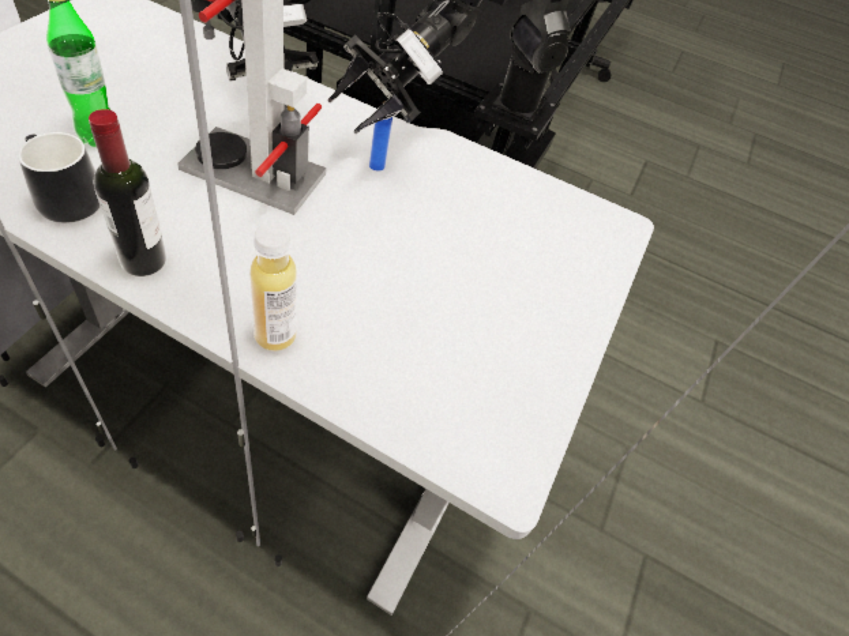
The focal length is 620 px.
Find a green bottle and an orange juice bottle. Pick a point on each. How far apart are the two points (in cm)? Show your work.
Green bottle: pixel (83, 68), depth ~ 87.7 cm
Orange juice bottle: pixel (280, 327), depth ~ 74.1 cm
Offset in the image plane ~ 47.0 cm
Depth offset = 87.7 - 74.1 = 13.6 cm
Distance = sqrt(offset in the image plane**2 + depth offset**2) = sqrt(47.0**2 + 13.6**2) = 48.9 cm
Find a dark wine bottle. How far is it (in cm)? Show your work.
Location: (141, 217)
Edges: (98, 201), (149, 184)
Apparent span = sqrt((149 - 98)**2 + (201 - 184)**2) = 54 px
True span ~ 6.3 cm
Depth = focal length * true span / apparent span = 620 * 6.3 / 54 = 72.3 cm
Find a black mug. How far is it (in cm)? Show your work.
Location: (60, 165)
Edges: (47, 133), (74, 221)
Apparent span = sqrt((74 - 47)**2 + (221 - 133)**2) = 92 px
True span ~ 12.5 cm
Depth = focal length * true span / apparent span = 620 * 12.5 / 92 = 84.2 cm
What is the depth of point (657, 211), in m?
2.219
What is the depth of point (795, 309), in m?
1.990
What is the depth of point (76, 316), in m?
1.656
